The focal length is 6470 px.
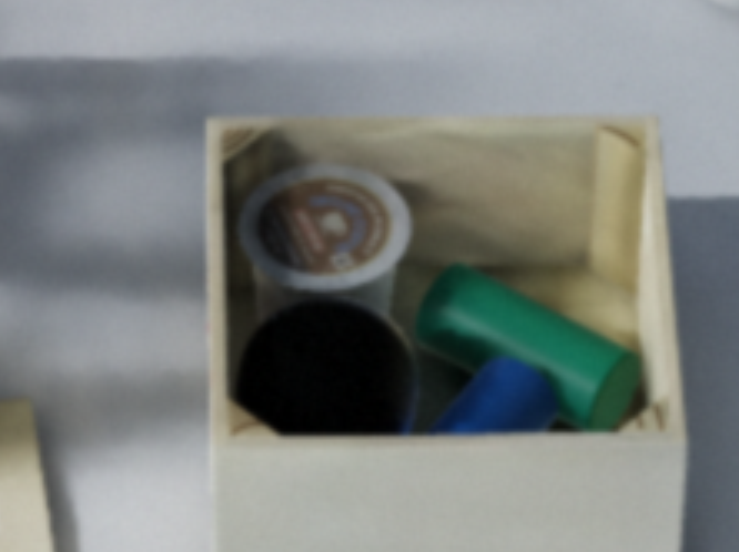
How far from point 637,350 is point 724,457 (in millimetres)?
45

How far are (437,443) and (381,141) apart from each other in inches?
5.01

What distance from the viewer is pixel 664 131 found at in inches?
77.66

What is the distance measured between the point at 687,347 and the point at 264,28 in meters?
0.185

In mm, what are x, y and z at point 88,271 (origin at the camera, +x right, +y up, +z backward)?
(-84, 1, -1927)

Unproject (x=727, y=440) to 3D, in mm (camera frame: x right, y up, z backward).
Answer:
(104, -48, -1883)

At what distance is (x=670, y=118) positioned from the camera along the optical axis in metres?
1.977

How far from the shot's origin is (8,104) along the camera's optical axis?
197.6 cm

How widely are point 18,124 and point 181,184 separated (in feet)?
0.184

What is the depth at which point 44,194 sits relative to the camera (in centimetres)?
194.9

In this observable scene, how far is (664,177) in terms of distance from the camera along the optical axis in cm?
195.8

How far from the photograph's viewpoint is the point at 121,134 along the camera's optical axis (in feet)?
6.456

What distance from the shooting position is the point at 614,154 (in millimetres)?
1885

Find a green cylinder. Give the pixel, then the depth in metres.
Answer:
(577,360), 1.862 metres

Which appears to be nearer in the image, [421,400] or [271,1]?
[421,400]

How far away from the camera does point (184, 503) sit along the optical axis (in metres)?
1.862

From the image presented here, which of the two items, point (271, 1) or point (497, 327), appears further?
point (271, 1)
